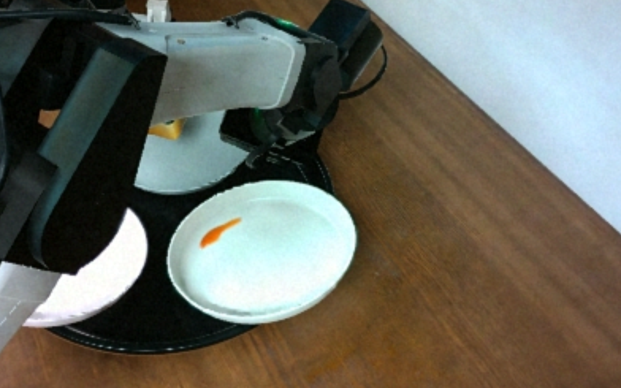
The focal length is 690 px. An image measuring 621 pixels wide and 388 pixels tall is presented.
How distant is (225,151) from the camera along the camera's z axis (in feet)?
2.60

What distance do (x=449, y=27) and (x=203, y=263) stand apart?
45.0 cm

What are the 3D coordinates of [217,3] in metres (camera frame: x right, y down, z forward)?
(-0.139, -0.285, 1.024)

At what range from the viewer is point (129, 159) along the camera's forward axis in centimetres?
36.2

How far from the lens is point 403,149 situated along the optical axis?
0.83 meters

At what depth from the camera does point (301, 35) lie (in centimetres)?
53.5

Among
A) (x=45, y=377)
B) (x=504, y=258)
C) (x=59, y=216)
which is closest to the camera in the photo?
(x=59, y=216)

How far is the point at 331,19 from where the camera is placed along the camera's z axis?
2.004 feet

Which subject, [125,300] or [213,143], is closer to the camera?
[125,300]

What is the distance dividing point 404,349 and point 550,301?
16.0 centimetres

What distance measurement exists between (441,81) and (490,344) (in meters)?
0.39

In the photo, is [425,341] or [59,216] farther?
[425,341]

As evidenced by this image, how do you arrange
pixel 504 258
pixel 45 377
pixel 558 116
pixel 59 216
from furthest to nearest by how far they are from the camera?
pixel 558 116 > pixel 504 258 > pixel 45 377 > pixel 59 216

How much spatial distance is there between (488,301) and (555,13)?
30.9 centimetres

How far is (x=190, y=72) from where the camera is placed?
40.7cm

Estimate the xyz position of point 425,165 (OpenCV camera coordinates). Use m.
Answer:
(0.134, -0.034, 0.815)

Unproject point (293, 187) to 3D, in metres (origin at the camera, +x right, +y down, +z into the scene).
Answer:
(-0.018, -0.007, 0.737)

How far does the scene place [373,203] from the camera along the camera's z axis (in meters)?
0.77

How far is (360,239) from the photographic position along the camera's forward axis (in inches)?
28.90

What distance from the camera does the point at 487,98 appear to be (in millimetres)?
875

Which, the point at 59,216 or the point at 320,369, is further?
the point at 320,369

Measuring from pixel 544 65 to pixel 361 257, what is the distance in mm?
296

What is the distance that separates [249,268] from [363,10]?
0.27 metres
